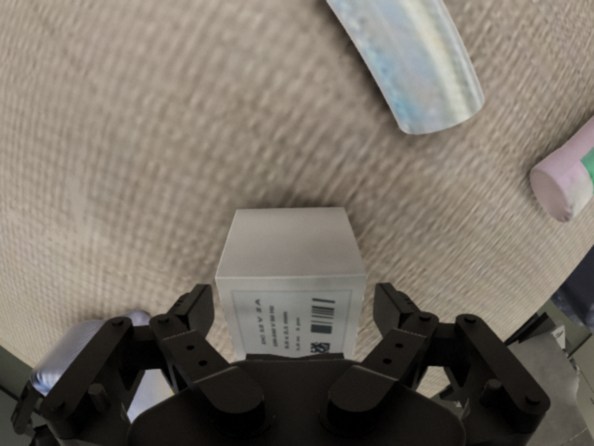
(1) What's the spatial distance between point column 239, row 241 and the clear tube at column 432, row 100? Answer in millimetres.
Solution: Approx. 101mm.
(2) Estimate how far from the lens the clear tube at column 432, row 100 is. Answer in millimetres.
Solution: Approx. 93mm.
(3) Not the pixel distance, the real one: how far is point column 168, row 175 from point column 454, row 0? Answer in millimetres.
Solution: Approx. 180mm.
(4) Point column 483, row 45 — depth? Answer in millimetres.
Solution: Approx. 112mm.
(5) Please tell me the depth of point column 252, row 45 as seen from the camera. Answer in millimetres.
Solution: Approx. 116mm.
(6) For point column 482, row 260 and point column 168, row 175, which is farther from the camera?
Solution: Point column 482, row 260.
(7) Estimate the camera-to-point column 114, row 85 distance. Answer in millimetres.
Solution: Approx. 120mm.
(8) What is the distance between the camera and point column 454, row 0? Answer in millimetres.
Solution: Approx. 101mm.
